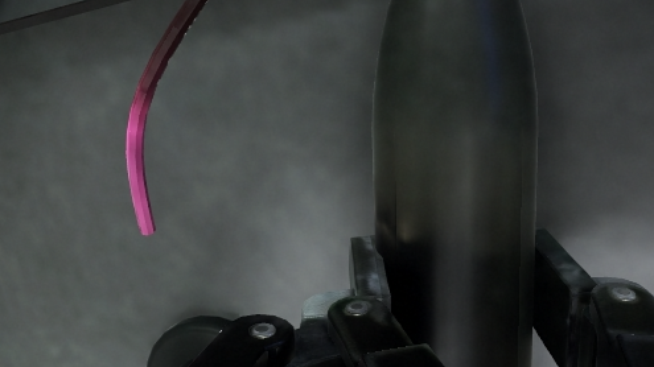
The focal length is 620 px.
- Depth of point (398, 252) from the viewer?
- Roughly 0.142 m.
- Calculate the distance from point (116, 217) to point (398, 252).
- About 0.119 m, straight-line.
- Camera distance of point (319, 350)?
- Estimated at 0.118 m.
- Estimate the camera's range to point (513, 295).
- 0.140 m, roughly.
- Give an estimate of the distance between point (151, 145) and point (513, 295).
- About 0.128 m.
- Need the farther of point (116, 217) and point (535, 65) from the camera.
- Point (116, 217) is further.
- Between point (535, 65) and point (319, 350), what's the distance?
- 0.101 m
- For this image, determine the depth of point (151, 145).
- Somewhere near 0.208 m.
